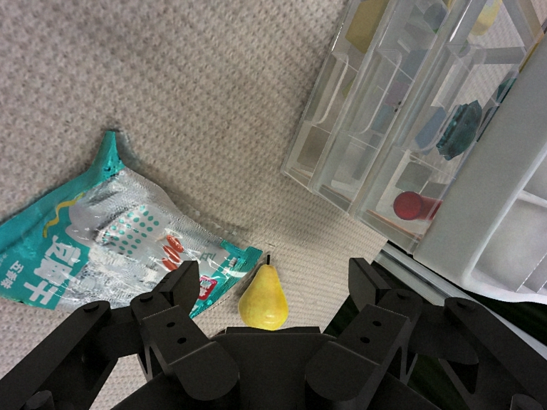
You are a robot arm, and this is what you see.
Input: Between pixel (86, 218) and the yellow pear located at (271, 314), which is nearer the lens? Tell me briefly.
Output: Pixel (86, 218).
Input: Who's farther from the camera here, pixel (509, 329) or pixel (24, 388)? Answer in a sentence.
Output: Pixel (509, 329) is deeper.
Input: How far away from the viewer does pixel (202, 307) sit? Tell me briefly.
Output: About 31.6 cm from the camera.
Input: Estimate how far pixel (125, 314) lies from the yellow pear located at (271, 314) in the physical scene. Answer in a sentence.
Output: They're about 26.5 cm apart.
Input: Depth comparison between pixel (157, 371) and pixel (65, 290): which is farther? Answer in a sentence.
Output: Pixel (65, 290), it's more distant.
Input: How far does pixel (202, 307) sit from pixel (86, 218)? Tell me briefly.
Output: Estimated: 18.0 cm.
Input: depth from camera for pixel (125, 314)
Tell me briefly.
Output: About 9.8 cm from the camera.
